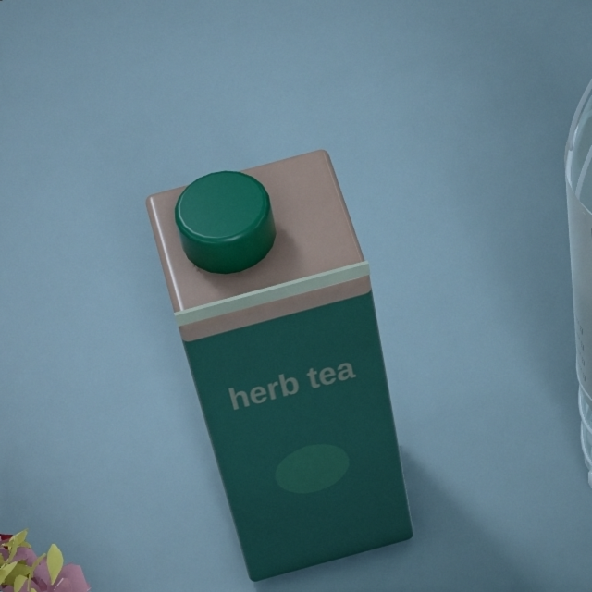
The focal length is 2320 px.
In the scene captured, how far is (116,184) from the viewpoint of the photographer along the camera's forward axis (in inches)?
28.69

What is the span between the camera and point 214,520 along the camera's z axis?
64.6 cm

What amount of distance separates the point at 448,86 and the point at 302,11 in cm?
6.1

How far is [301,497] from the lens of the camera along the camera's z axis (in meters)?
0.604

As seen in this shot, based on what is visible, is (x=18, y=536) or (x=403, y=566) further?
(x=403, y=566)

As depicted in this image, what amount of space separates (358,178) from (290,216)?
16.4 centimetres

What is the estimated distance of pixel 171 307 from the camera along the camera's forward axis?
69.5 centimetres

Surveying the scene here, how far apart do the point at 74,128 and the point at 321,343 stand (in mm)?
215

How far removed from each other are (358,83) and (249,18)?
4.9cm

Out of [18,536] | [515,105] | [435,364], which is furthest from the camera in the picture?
[515,105]

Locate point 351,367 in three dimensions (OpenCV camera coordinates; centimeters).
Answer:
(1.4, 1.8, 56.7)

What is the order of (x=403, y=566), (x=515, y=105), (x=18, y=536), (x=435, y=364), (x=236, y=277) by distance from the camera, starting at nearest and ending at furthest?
1. (x=18, y=536)
2. (x=236, y=277)
3. (x=403, y=566)
4. (x=435, y=364)
5. (x=515, y=105)

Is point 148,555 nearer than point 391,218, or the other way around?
point 148,555

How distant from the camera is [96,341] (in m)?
0.691

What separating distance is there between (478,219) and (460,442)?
82mm

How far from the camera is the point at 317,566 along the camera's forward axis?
632mm

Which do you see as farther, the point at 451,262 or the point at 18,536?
the point at 451,262

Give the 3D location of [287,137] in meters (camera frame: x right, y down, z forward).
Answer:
(-0.003, -0.050, 0.732)

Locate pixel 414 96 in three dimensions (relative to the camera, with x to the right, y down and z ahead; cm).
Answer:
(3.8, -6.3, 73.5)

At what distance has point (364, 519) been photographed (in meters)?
0.618

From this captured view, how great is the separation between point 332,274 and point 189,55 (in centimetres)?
23.8

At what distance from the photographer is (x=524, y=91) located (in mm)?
730

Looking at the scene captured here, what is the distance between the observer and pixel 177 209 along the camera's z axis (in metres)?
0.545
